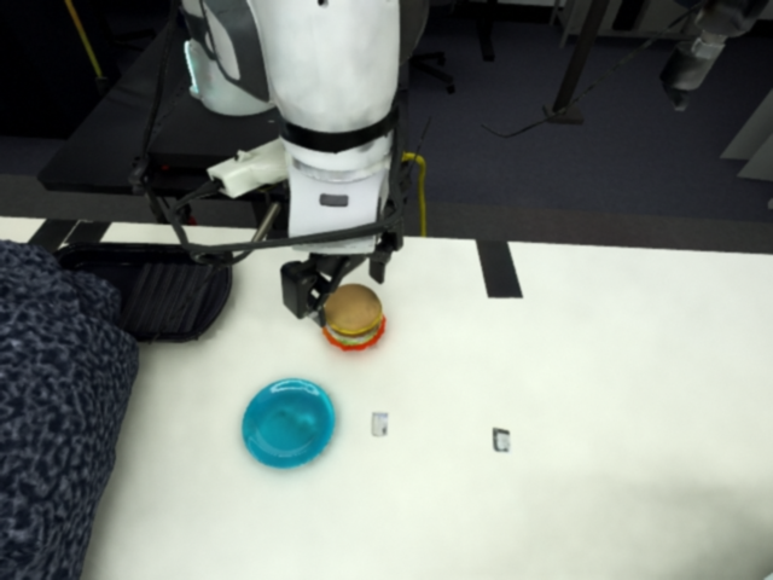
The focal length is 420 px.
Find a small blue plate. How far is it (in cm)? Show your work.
Location: (285, 415)
Opposite edges: (257, 392), (318, 454)
Apparent size = √((318 − 257)² + (454 − 392)²) = 87 px
Actual size ≈ 9.9 cm
Distance = focal length × actual size / apparent size = 420 × 9.9 / 87 = 47.8 cm
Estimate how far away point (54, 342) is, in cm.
35.5
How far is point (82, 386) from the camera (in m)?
0.355
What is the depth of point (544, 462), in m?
0.445
